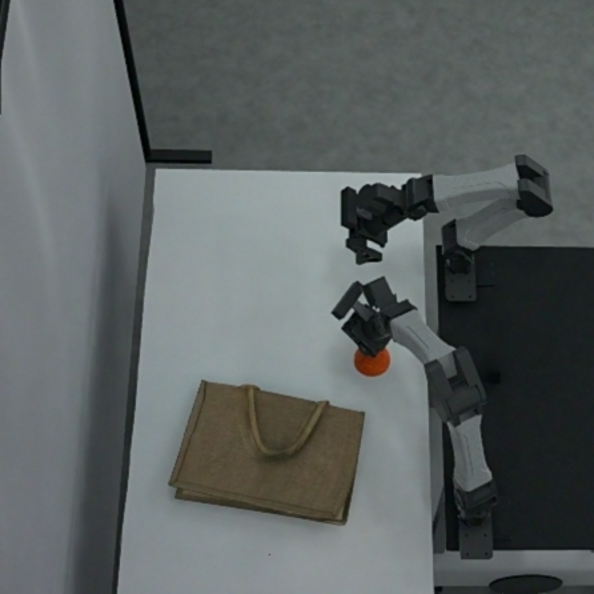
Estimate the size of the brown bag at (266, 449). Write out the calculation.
True span ≈ 38.5 cm
Edge pixels: (184, 436), (356, 465)
Span in pixels = sqrt((356 - 184)^2 + (465 - 436)^2) = 174 px
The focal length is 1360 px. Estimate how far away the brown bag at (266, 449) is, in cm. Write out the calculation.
Depth = focal length * true span / span in pixels = 1360 * 38.5 / 174 = 300.9 cm
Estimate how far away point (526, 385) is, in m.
3.091
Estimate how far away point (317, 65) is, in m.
4.455
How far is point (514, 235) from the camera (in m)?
4.216
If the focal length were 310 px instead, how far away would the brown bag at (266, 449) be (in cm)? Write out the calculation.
Depth = focal length * true span / span in pixels = 310 * 38.5 / 174 = 68.6 cm
